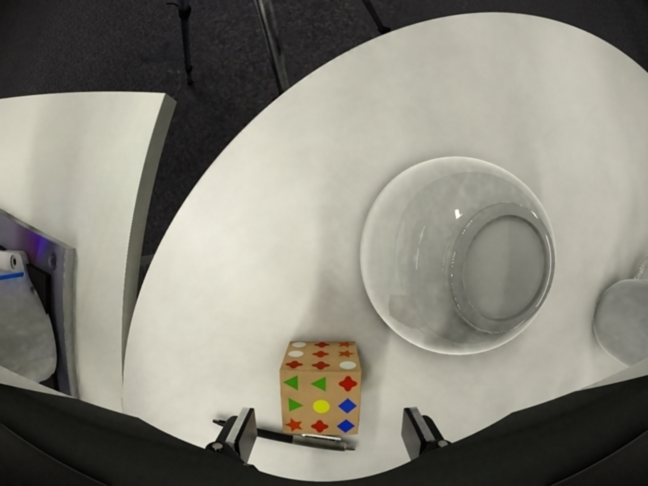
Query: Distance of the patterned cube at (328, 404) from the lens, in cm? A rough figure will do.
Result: 18 centimeters
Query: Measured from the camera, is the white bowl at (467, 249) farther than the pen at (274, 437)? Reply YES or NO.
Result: NO
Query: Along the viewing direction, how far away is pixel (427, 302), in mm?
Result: 160 millimeters
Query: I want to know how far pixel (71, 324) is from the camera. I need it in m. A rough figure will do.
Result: 0.24 meters
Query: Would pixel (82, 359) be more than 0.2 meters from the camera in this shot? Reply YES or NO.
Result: YES
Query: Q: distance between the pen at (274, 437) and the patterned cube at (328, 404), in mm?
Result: 98 millimeters
